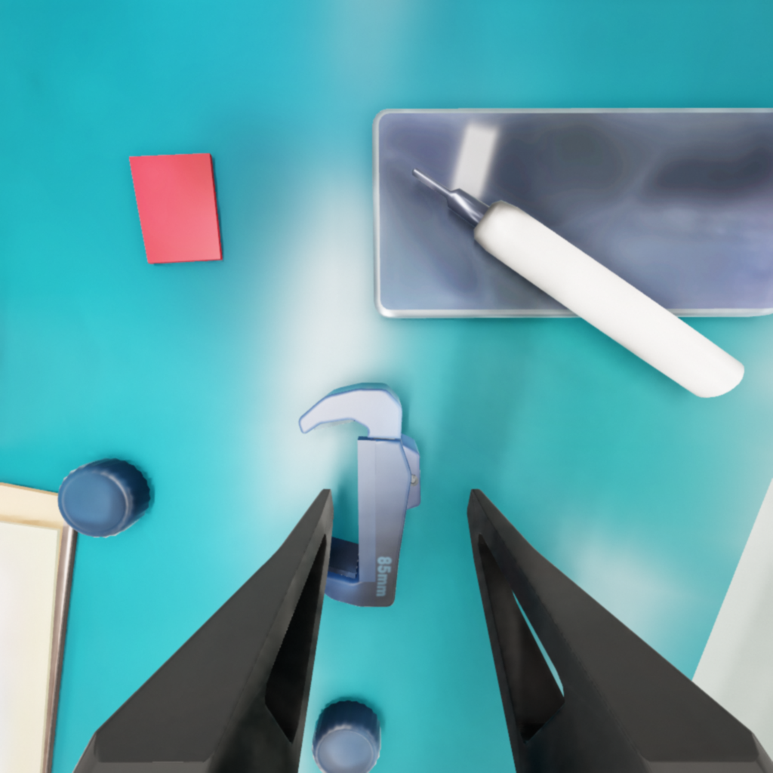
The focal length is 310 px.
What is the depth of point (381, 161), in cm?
11.3
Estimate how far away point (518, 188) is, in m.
0.115
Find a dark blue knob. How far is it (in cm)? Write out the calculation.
Pixel: (110, 509)
Edge pixels: (85, 463), (122, 531)
Size in the image = sqrt((122 - 85)**2 + (531 - 463)**2) = 77 px
Physical size ~ 3.2 cm
Depth = focal length * physical size / size in the image = 310 * 3.2 / 77 = 12.9 cm
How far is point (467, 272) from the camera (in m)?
0.118
